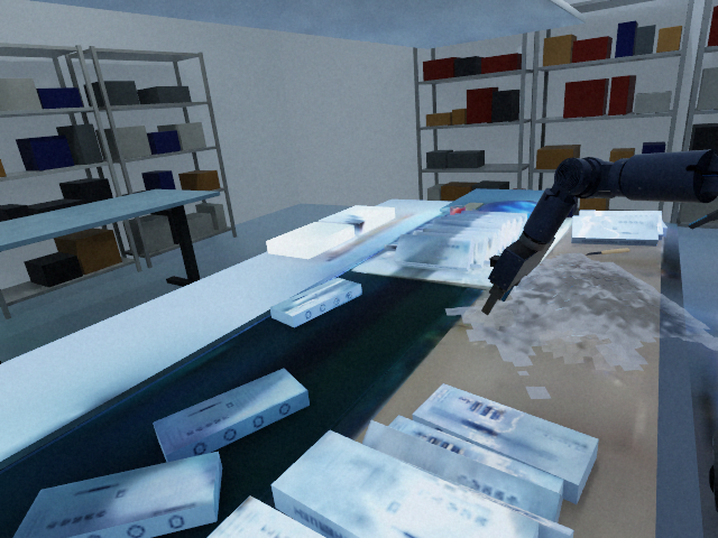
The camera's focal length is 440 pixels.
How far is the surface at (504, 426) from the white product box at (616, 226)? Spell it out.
nine hundred seventy-five millimetres
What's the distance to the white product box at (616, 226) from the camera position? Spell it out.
one thousand three hundred seven millimetres
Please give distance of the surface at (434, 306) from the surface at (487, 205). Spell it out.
eight hundred twenty-three millimetres
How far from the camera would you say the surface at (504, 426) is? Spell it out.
five hundred eighty-nine millimetres
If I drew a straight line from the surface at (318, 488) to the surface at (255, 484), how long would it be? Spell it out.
two hundred nine millimetres
